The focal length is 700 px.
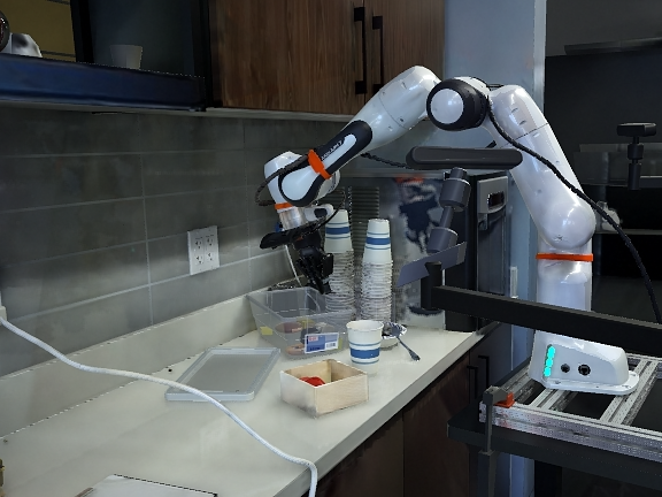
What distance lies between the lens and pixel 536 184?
4.504ft

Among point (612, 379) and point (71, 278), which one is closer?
point (612, 379)

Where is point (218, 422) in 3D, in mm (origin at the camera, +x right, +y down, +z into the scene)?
(-218, 340, 1370)

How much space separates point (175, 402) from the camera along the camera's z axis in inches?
58.61

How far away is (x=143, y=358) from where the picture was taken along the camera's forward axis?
1648 mm

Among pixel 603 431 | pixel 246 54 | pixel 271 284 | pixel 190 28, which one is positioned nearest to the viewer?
pixel 603 431

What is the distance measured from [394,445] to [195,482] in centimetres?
54.4

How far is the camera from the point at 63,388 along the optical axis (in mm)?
1455

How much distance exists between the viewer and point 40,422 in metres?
1.40

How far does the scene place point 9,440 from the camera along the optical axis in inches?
52.17

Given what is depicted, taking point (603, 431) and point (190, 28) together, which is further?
point (190, 28)

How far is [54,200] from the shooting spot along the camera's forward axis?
1.43 m

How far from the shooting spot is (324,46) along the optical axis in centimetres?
165.1

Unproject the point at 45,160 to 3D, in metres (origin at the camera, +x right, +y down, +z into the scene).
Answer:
(-0.568, -0.175, 1.410)

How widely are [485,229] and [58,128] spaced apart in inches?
48.89

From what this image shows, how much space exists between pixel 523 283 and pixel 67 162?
1496 mm

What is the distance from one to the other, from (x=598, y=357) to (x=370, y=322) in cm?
51.7
